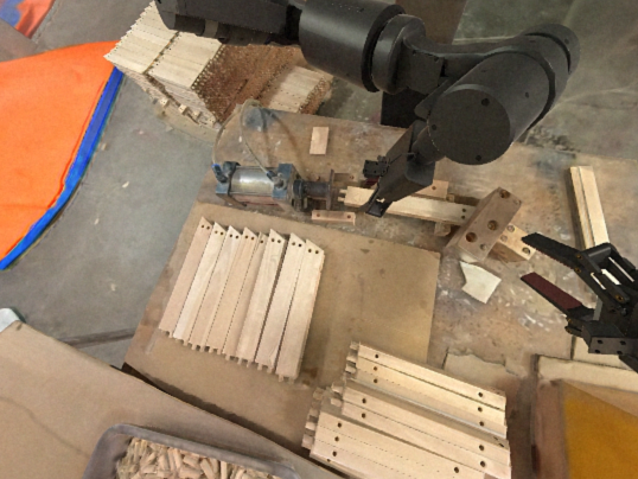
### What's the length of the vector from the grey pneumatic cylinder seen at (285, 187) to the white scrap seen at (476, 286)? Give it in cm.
47.8 centimeters

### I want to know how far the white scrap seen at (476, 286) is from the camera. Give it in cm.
48.0 centimeters

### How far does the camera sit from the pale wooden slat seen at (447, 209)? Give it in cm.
47.5 centimeters

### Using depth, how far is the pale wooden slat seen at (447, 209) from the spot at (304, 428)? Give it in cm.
55.9 centimeters

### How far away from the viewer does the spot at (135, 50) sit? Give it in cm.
114.9 centimeters

